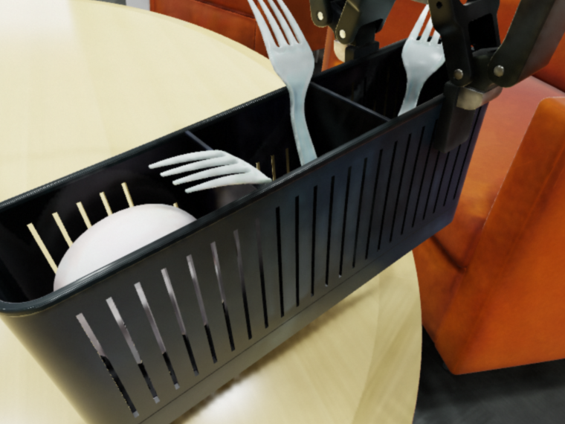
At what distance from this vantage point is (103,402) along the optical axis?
0.580 ft

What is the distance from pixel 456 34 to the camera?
194 mm

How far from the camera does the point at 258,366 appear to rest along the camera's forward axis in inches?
10.79

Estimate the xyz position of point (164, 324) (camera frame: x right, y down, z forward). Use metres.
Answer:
(-0.045, 0.043, 0.174)

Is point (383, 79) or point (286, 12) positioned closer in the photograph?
point (286, 12)

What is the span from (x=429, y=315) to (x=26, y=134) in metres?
0.666

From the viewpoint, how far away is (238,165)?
0.553 feet

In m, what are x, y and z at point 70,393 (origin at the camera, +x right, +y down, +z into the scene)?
(-0.079, 0.068, 0.169)

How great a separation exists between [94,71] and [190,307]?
0.581 meters

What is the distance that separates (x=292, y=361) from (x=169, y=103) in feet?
1.363

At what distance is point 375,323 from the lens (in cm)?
31.1

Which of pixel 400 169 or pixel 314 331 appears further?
pixel 314 331

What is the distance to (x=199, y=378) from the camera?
0.692ft

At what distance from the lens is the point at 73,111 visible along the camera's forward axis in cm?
53.8

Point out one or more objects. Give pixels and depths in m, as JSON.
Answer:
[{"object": "white fork", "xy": [242, 167], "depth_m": 0.169}, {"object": "utensil", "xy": [293, 68], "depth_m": 0.226}]

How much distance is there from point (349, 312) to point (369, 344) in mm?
28

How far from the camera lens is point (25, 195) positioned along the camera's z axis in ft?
0.571

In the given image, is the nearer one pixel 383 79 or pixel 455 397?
pixel 383 79
